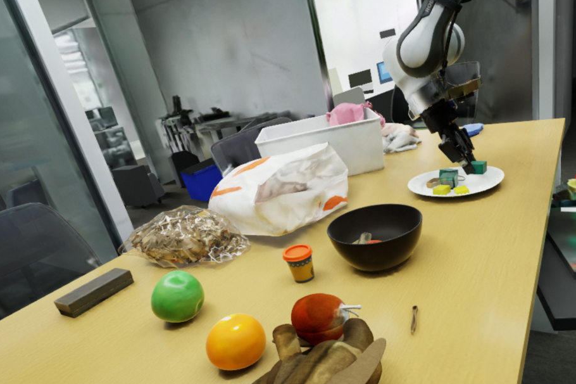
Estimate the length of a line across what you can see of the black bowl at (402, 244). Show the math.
True size ≈ 14.8 cm
Edge pixels: (334, 247), (421, 230)
Size in pixels = √((421 - 334)² + (247 - 230)²) = 89 px
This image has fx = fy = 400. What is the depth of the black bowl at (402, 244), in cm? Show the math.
Distance = focal length × true size / size in pixels = 400 × 14.8 / 89 = 66.5 cm
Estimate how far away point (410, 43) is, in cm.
79.2
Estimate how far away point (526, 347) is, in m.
0.499
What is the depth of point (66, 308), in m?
0.734
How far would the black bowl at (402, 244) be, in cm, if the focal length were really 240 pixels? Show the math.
Distance = focal length × true size / size in pixels = 240 × 14.8 / 89 = 39.9 cm
